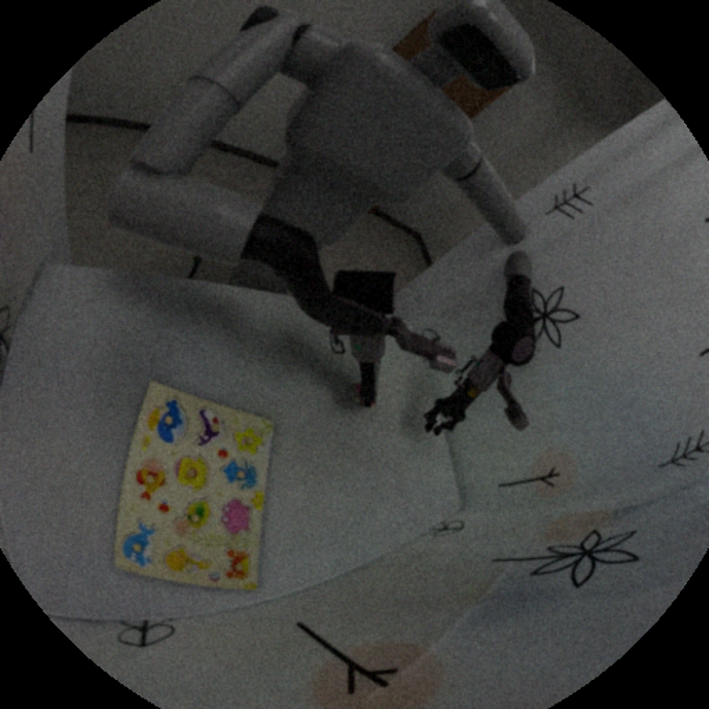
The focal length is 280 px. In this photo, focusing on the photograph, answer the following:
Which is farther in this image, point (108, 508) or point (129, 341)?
point (129, 341)

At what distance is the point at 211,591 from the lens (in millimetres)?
270

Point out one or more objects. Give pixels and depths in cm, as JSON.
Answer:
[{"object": "cream wooden puzzle board", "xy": [225, 529], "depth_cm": 33.4}]

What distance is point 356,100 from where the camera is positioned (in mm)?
257

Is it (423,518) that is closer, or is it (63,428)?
(63,428)

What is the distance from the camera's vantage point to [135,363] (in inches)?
13.96

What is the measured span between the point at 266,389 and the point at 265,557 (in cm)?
29.9

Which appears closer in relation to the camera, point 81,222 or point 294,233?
point 294,233

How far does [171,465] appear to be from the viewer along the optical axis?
32.6 centimetres

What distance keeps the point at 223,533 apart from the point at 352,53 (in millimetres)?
689

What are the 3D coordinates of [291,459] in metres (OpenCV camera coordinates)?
(-0.112, 0.185, 0.461)

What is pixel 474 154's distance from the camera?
0.385 meters

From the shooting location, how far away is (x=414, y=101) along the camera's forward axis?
262 mm

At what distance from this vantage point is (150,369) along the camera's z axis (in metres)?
0.369

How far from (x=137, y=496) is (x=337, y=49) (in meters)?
0.671

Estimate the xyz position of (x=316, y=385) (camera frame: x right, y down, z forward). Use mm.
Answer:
(-78, 64, 563)

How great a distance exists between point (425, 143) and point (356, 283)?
9.97 inches

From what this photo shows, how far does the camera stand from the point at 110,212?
0.196 m
